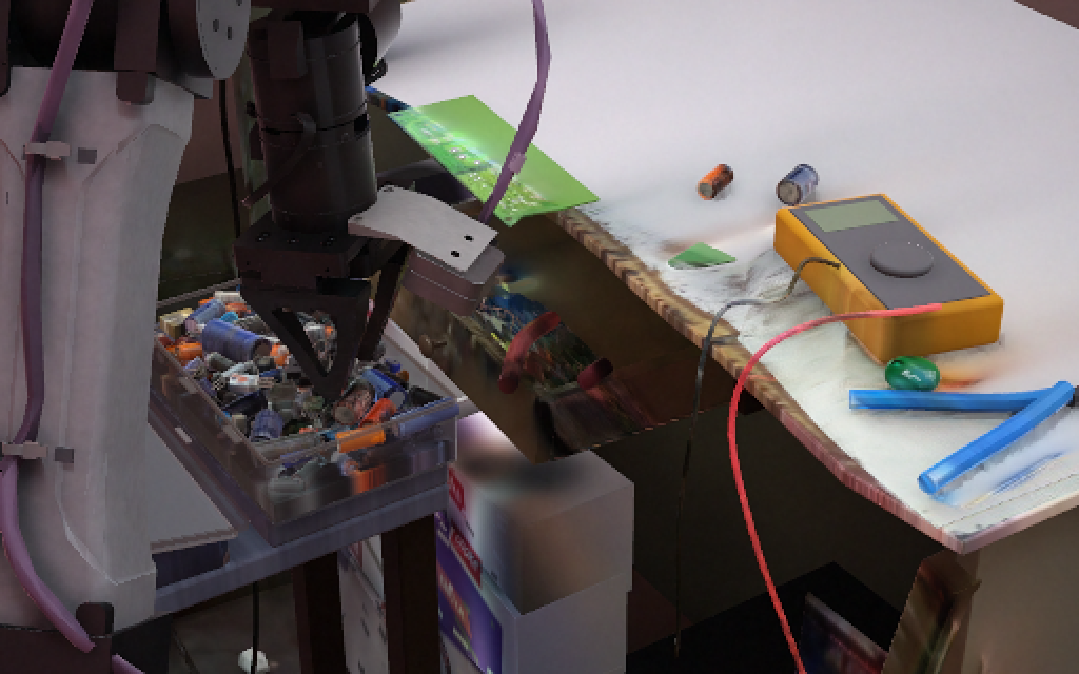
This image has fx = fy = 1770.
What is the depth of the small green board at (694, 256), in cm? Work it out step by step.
Physical span ≈ 3.2 cm
Endpoints: (668, 260), (722, 252)
Span in pixels = √((722 − 668)² + (260 − 252)²) = 55 px
Depth = focal length × physical span / span in pixels = 1770 × 3.2 / 55 = 103.0 cm
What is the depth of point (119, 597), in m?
0.616
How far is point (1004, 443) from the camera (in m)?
0.829
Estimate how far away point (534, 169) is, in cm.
110.2
